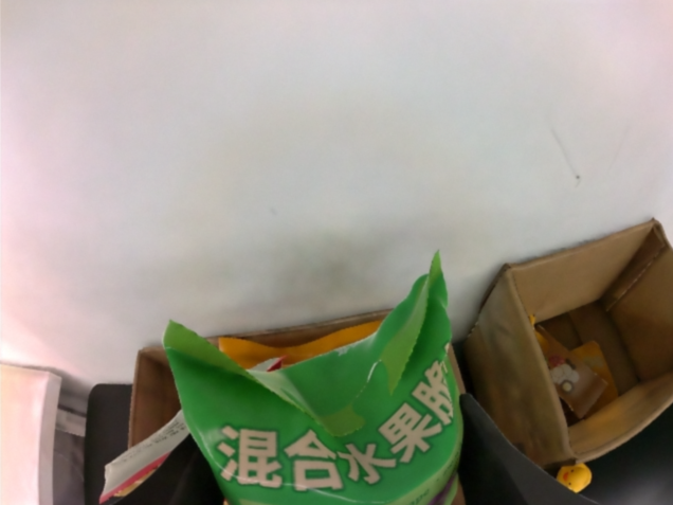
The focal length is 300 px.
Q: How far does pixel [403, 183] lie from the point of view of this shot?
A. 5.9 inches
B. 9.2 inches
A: A. 5.9 inches
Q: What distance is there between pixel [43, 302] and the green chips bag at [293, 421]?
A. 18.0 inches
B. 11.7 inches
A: B. 11.7 inches
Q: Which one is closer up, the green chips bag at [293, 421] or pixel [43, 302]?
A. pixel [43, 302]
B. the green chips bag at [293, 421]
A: B. the green chips bag at [293, 421]
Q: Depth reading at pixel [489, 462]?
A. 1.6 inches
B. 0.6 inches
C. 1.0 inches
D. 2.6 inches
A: D. 2.6 inches
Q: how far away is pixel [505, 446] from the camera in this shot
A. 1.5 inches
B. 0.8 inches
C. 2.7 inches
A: C. 2.7 inches
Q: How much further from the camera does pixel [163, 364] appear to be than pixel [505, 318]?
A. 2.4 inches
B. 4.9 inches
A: A. 2.4 inches
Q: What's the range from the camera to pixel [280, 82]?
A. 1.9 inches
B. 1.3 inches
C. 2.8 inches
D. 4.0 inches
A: D. 4.0 inches
